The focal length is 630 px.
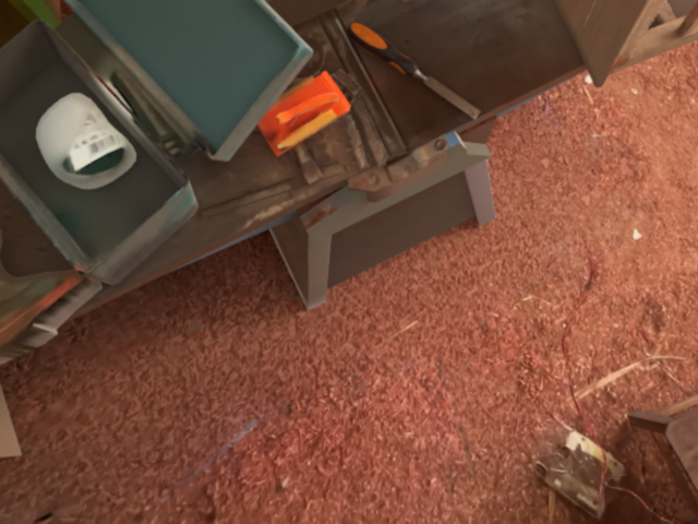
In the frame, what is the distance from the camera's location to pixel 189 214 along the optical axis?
1.05 meters

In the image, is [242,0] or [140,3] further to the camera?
[140,3]

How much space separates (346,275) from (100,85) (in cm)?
85.8

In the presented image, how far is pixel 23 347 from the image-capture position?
1016 millimetres

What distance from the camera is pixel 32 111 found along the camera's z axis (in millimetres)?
1119

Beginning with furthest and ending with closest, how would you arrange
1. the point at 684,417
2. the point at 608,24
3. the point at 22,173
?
the point at 684,417
the point at 22,173
the point at 608,24

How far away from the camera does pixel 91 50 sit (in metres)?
1.02

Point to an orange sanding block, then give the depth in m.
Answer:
(328,105), 1.053 m

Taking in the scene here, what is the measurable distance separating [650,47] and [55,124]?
3.214 ft

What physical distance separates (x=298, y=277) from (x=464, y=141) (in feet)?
2.33

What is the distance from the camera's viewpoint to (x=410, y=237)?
65.12 inches

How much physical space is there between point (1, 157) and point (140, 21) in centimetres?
33.7

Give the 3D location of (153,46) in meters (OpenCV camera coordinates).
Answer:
(-0.319, -0.352, 1.032)

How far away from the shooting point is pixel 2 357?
101.6cm

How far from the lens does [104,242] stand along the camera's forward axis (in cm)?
106.4

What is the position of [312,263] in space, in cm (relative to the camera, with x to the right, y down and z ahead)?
(-8.5, 0.4, 146.8)

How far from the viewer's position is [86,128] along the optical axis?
3.344 feet

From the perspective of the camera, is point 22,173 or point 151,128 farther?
point 22,173

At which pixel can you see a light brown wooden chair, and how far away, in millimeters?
(611, 27), 954 millimeters
